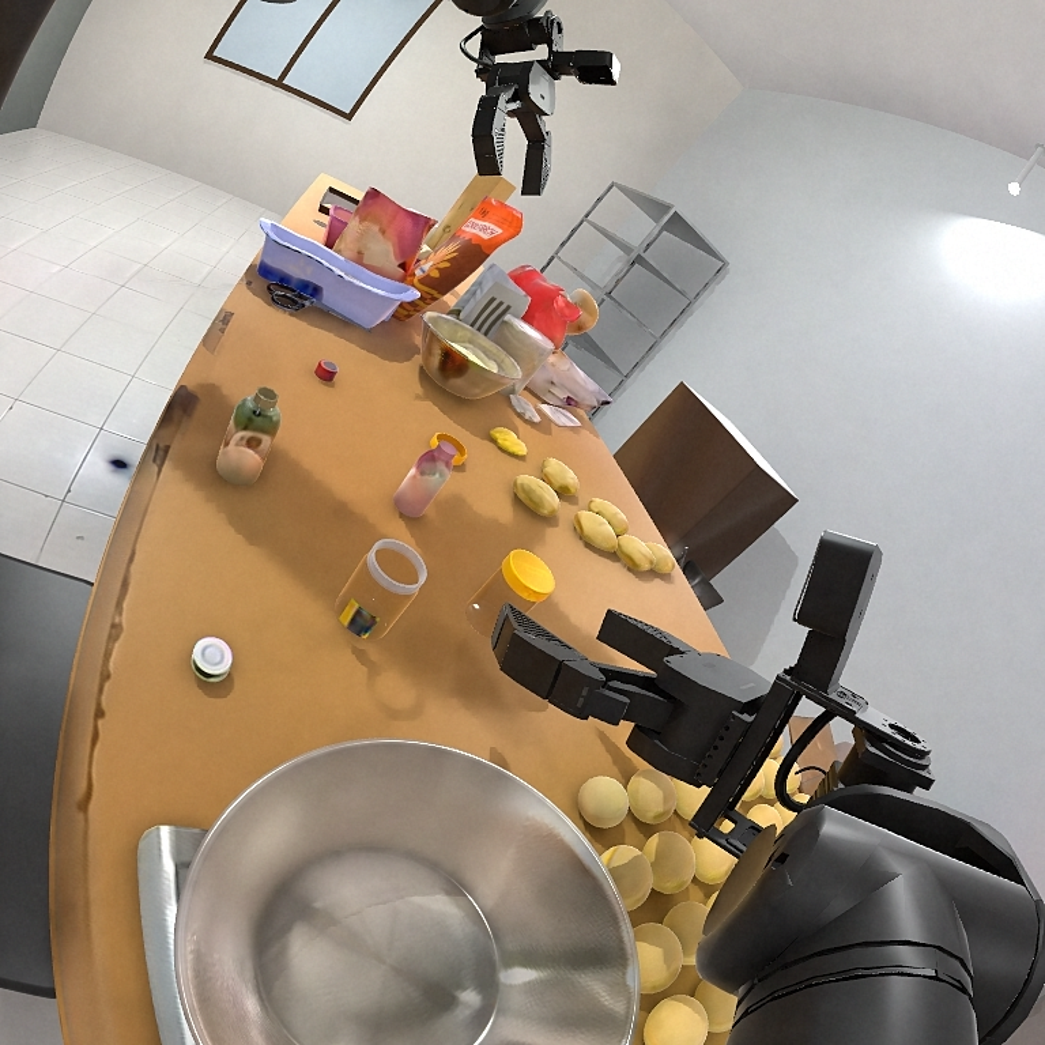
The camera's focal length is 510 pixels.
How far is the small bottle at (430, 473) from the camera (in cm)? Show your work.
Actual size ≈ 7.7 cm
Edge pixels: (403, 514), (450, 443)
Apparent size = √((450 − 403)² + (514 − 443)²) = 85 px
Depth = focal length × actual size ÷ apparent size = 510 × 7.7 ÷ 85 = 46.2 cm
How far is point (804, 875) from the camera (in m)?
0.11
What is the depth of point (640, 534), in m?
0.79
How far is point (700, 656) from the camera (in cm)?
28.8
